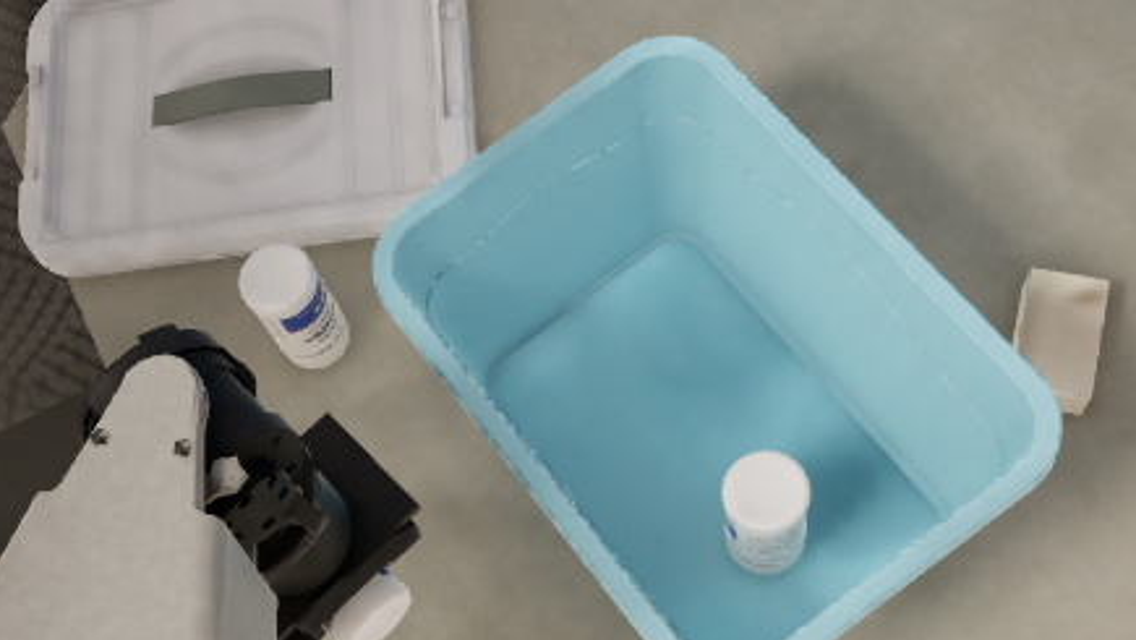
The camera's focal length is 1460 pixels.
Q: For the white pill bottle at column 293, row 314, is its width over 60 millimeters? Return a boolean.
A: False
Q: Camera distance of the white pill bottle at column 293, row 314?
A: It's roughly 849 millimeters from the lens.
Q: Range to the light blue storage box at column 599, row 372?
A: Somewhere near 882 millimeters.
